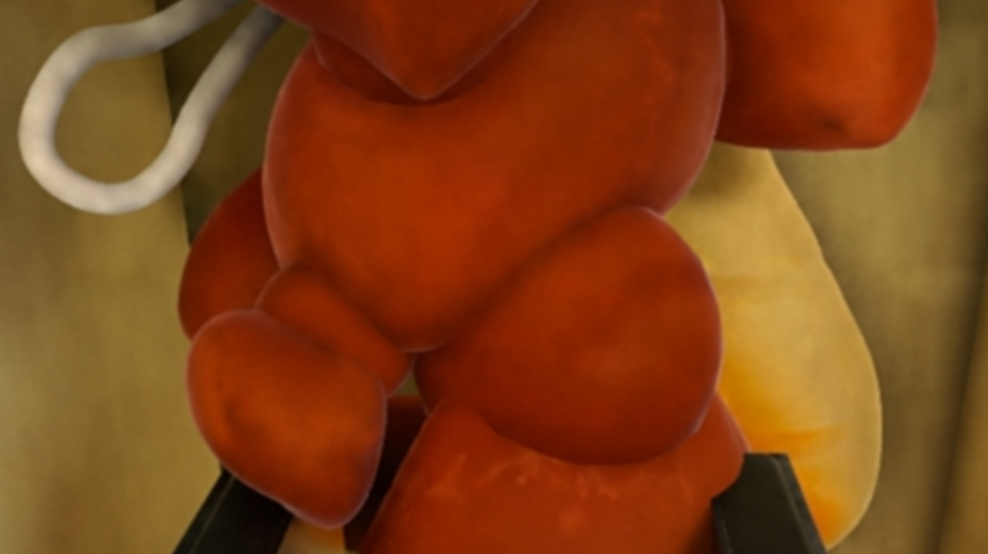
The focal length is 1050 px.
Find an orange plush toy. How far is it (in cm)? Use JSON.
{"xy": [578, 65], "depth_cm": 6.4}
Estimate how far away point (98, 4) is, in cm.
10.8
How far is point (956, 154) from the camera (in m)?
0.13
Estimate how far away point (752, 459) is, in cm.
8.2
